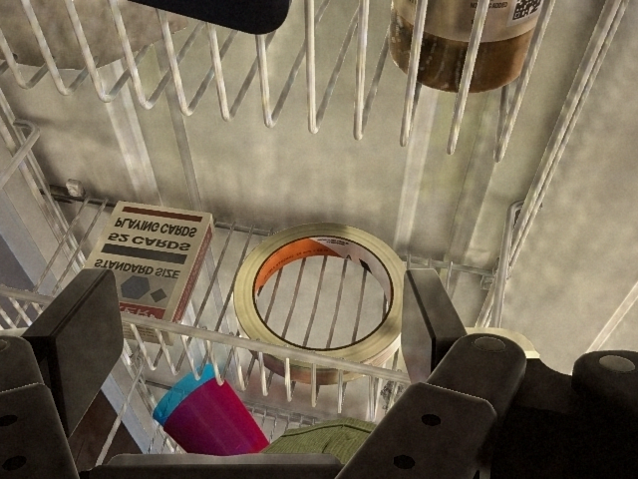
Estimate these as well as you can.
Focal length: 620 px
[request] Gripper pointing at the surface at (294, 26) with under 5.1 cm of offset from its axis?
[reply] No.
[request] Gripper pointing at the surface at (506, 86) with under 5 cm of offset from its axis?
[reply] No.
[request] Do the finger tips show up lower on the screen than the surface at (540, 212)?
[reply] Yes.
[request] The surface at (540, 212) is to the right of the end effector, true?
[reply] Yes.
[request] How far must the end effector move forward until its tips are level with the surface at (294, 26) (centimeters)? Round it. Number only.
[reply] 17
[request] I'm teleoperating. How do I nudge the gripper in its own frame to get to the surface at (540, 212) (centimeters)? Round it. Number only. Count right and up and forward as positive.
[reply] [14, -3, 19]
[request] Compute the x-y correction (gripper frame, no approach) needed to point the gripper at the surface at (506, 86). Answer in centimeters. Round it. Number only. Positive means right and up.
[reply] [7, 5]
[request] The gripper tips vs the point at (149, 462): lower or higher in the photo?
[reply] Higher.
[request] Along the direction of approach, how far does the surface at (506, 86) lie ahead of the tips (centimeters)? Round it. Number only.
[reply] 5
